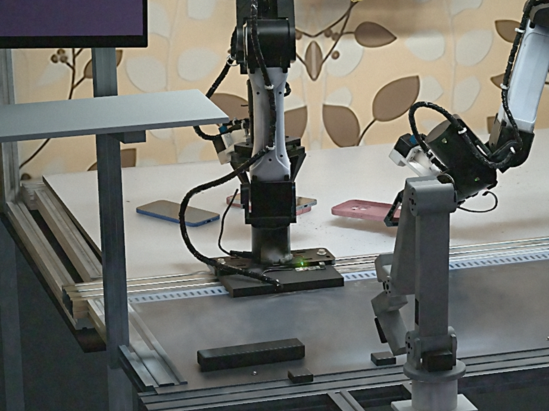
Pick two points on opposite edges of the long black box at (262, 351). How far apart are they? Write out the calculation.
Real span ≈ 15.7 cm
Opposite edges: (197, 360), (304, 346)
Span in the image = √((304 − 197)² + (360 − 346)²) = 108 px
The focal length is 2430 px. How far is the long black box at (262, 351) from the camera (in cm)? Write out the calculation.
Distance = focal length × real span ÷ span in the image = 2430 × 15.7 ÷ 108 = 353.2 cm
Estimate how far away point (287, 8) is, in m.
3.775
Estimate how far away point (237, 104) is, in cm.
464.4
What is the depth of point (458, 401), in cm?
319.7
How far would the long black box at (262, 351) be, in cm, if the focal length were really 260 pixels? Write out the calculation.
Distance = focal length × real span ÷ span in the image = 260 × 15.7 ÷ 108 = 37.8 cm
